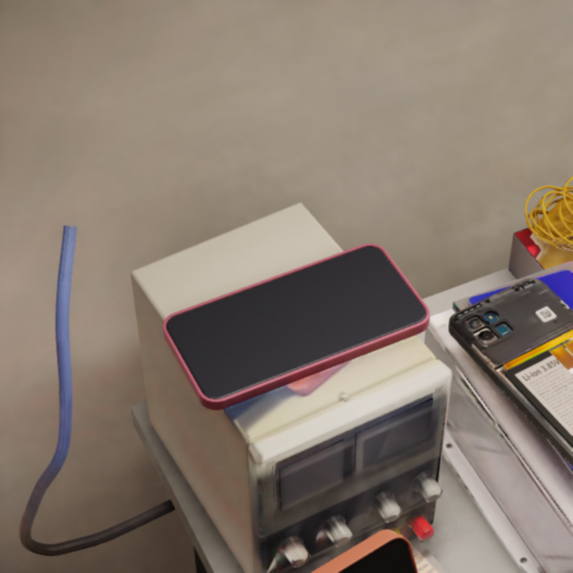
(1) Give me the range from the camera to the phone seen at [258, 357].
Solution: ~83.9 cm.
(2) Let me know the depth of point [339, 384].
Solution: ~83.4 cm.
(3) is point [257, 229] further away than 47 cm from cam
Solution: Yes.
(4) need distance point [377, 397] to the phone seen at [258, 357]
Solution: ~7.3 cm.
(5) What distance is point [505, 317] from the camera at?
Solution: ~91.8 cm.
(6) distance from point [183, 317] to point [433, 412]?
Solution: ~15.8 cm.
